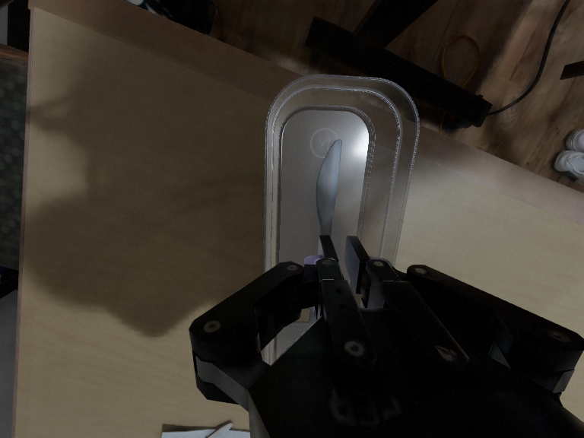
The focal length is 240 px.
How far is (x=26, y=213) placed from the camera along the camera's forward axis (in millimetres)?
185

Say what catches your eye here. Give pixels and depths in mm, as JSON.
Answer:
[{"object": "plastic knife", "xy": [328, 172], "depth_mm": 178}]

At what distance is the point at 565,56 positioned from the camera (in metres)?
0.862

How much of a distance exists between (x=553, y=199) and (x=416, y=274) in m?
0.187

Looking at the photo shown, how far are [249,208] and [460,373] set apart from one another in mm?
158

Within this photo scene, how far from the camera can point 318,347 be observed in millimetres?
78

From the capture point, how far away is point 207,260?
0.668 ft

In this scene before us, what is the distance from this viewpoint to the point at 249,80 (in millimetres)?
166

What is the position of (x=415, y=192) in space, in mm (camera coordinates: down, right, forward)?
(-22, 98, 194)

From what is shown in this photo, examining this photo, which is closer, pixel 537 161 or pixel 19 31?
pixel 19 31

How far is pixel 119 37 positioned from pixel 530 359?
0.838 feet

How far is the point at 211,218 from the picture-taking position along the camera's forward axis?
0.193 meters

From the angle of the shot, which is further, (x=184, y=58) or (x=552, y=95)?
(x=552, y=95)

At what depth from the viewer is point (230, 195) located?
188 mm

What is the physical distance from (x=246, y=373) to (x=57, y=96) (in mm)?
212

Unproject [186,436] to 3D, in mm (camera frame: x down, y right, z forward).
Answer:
(231, -112, 258)

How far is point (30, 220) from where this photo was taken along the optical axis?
187mm

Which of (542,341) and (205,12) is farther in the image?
(205,12)
